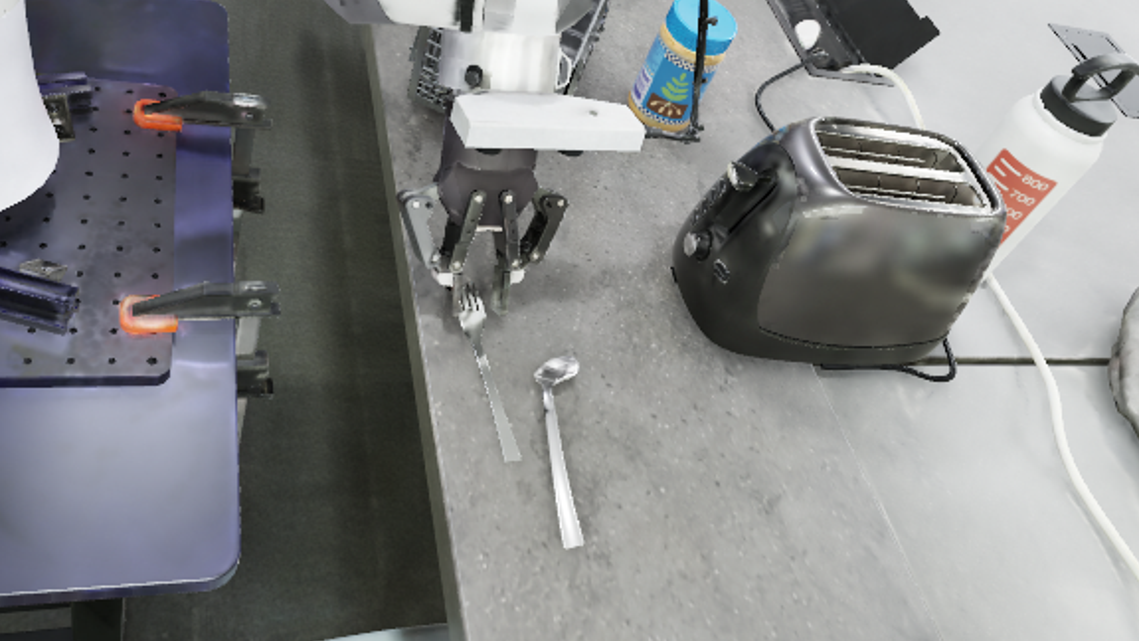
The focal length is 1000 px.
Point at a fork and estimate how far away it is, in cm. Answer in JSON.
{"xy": [501, 422], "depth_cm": 76.6}
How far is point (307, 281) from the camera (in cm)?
201.7
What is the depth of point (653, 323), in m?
0.891
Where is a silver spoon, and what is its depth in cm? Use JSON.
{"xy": [568, 517], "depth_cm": 72.2}
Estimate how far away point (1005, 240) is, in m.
1.007
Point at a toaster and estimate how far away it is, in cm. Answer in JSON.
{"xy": [890, 200], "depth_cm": 82.2}
